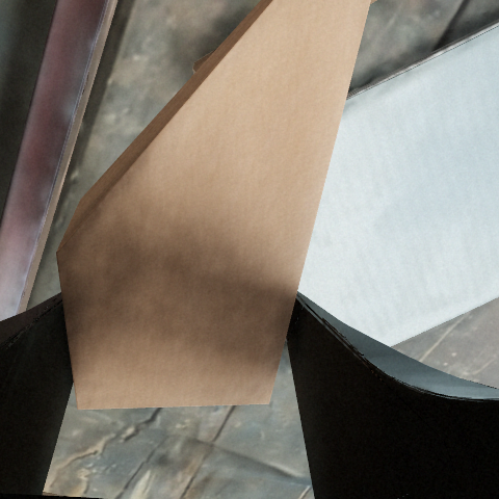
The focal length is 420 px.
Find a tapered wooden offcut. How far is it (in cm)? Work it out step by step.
Pixel: (165, 266)
Opposite edges: (142, 407), (239, 24)
Size in the image = √((239 - 142)² + (407 - 24)²) = 395 px
Actual size ≈ 11.8 cm
Depth = focal length · actual size / size in the image = 420 · 11.8 / 395 = 12.5 cm
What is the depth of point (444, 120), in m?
0.236
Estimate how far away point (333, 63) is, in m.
0.108
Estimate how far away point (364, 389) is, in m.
0.086
